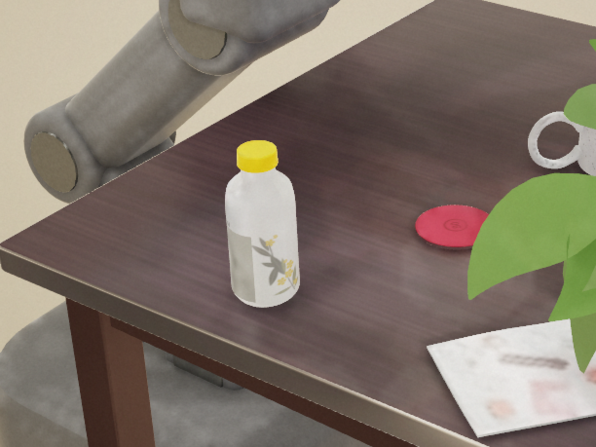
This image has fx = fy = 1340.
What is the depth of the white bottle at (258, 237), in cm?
134.0
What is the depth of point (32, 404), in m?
2.00
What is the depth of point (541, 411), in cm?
119.2
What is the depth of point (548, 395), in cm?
121.2
